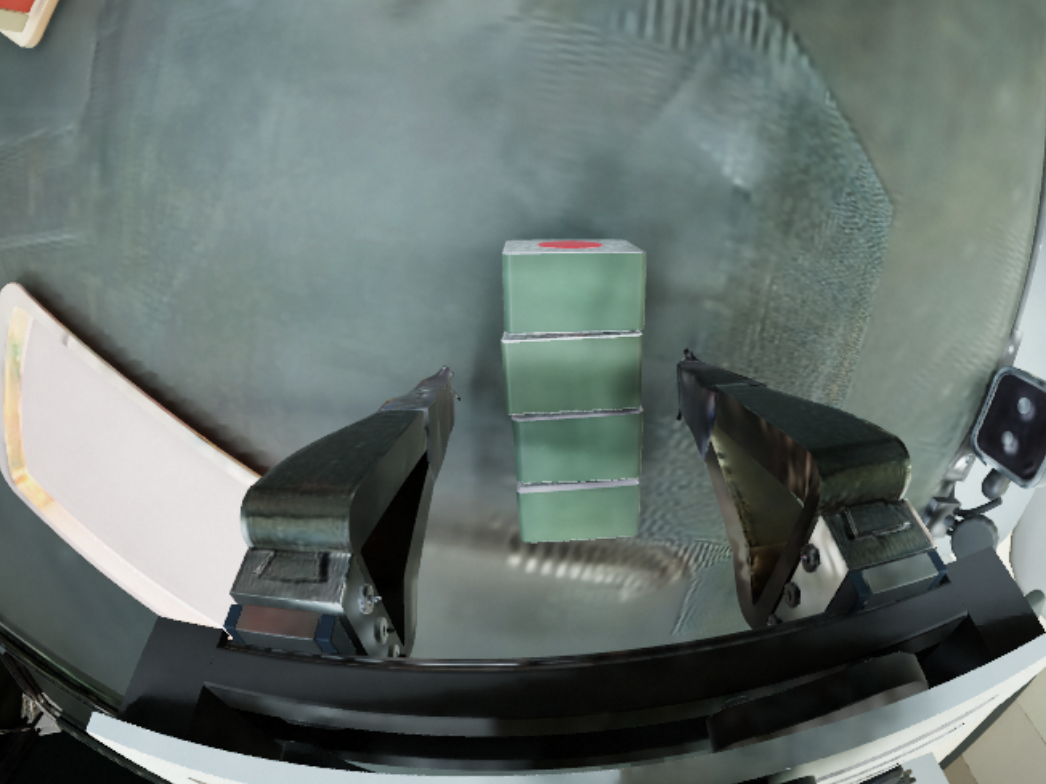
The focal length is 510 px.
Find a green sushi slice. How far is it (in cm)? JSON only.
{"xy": [608, 448], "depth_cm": 14.1}
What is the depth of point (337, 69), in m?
0.141
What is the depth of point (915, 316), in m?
0.164
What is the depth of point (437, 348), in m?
0.172
